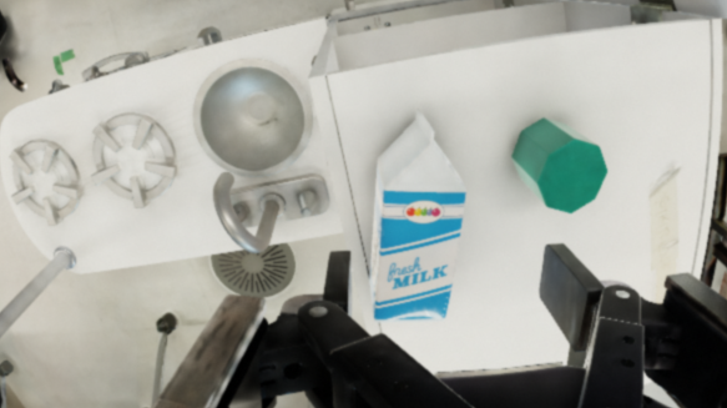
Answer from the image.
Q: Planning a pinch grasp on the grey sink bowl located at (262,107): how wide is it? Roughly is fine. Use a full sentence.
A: The grey sink bowl located at (262,107) is roughly 16 centimetres across.
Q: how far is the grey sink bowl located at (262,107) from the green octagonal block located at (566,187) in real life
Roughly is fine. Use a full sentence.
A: Between the green octagonal block located at (566,187) and the grey sink bowl located at (262,107), the distance is 54 centimetres.
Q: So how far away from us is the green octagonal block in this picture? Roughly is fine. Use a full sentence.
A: By my estimate, the green octagonal block is 22 centimetres from the camera.
